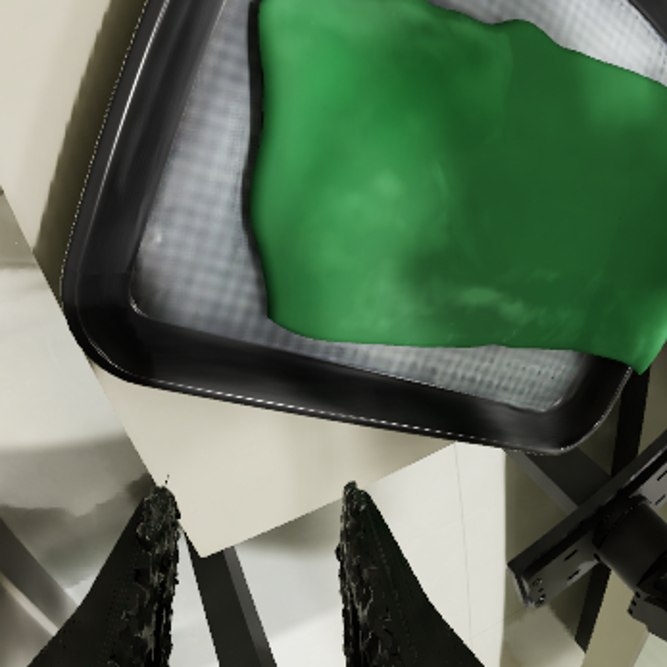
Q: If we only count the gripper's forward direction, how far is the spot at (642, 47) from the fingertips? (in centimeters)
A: 15.5 centimeters
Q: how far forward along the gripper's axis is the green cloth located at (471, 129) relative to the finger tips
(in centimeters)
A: 11.0 centimeters
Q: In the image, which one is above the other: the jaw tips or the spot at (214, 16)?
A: The spot at (214, 16)
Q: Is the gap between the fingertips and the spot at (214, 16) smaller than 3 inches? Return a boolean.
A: False
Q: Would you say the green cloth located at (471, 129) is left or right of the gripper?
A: Right
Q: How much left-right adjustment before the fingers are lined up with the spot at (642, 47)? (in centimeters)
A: Right 16.1 centimeters
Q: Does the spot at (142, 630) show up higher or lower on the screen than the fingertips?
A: Lower
